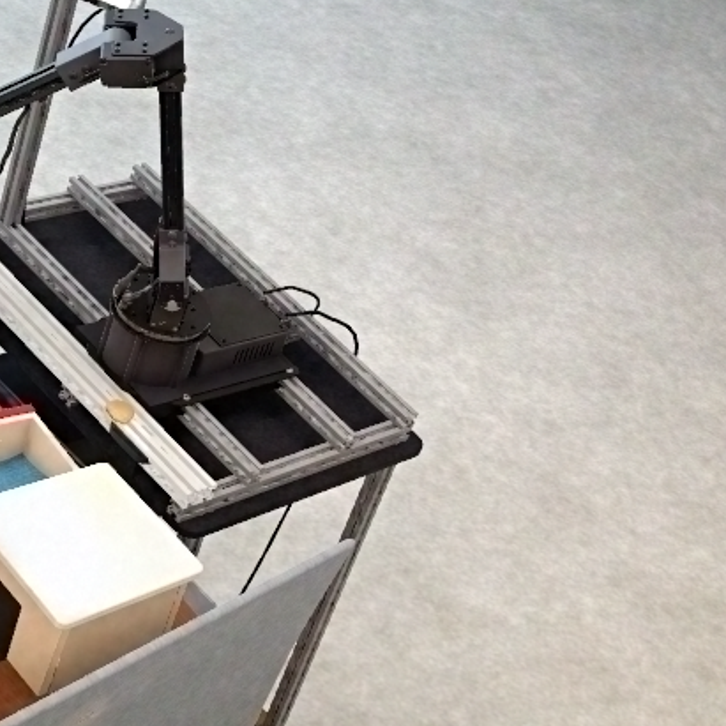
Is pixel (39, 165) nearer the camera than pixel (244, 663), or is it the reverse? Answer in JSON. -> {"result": "pixel (244, 663)"}
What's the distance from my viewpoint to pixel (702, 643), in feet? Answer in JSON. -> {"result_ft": 10}
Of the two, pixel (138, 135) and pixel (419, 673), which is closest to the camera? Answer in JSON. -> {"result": "pixel (419, 673)"}
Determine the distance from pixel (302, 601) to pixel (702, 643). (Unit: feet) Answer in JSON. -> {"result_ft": 5}
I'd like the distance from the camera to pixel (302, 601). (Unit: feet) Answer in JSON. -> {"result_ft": 5}
